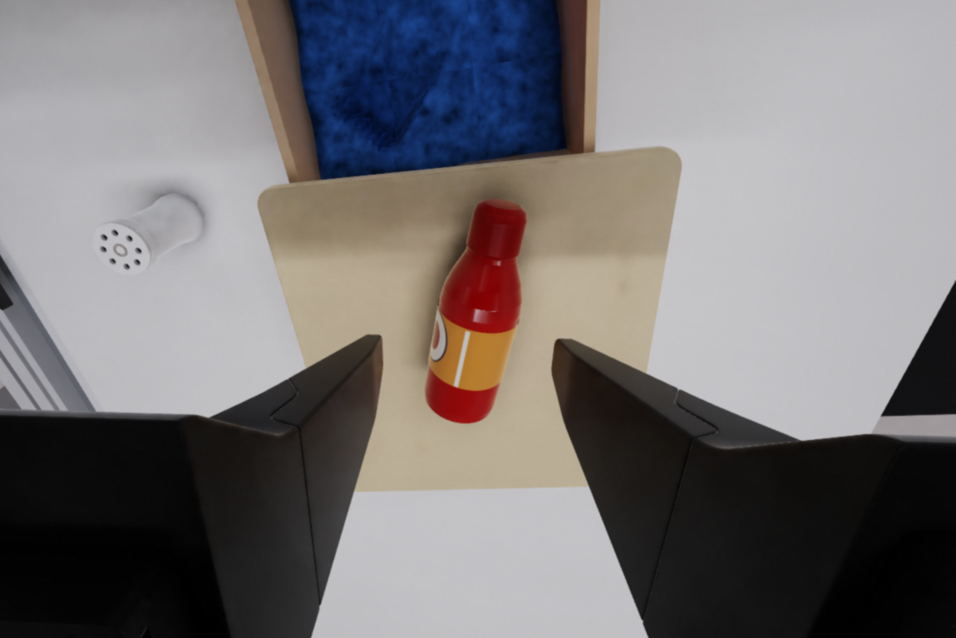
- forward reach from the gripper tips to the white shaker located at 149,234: 11 centimeters
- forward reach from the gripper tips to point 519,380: 6 centimeters
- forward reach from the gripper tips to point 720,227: 15 centimeters
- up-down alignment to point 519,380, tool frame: 4 centimeters down
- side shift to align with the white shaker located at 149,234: 16 centimeters left
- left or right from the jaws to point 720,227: right
